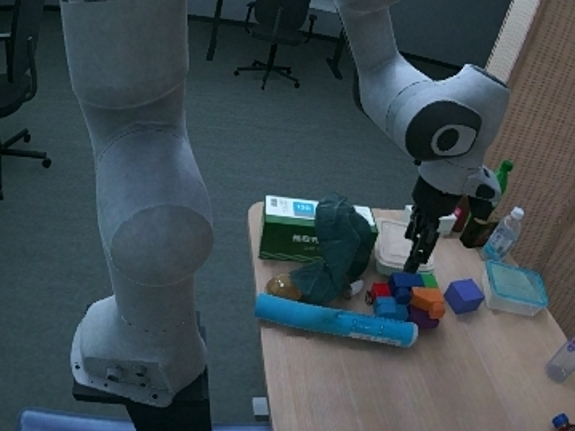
[request] Which sits in front relative to the camera, the long blue rolled package at (369, 329) or the surface at (526, 143)?
[reply] The long blue rolled package at (369, 329).
[request] Find the real distance, not the image one, between the teal rimmed container at (526, 282) and the surface at (353, 366). Round it.
[reply] 48 cm.
[request] i need the depth for the clear water bottle at (498, 237)
Round it.
[reply] 91 cm.
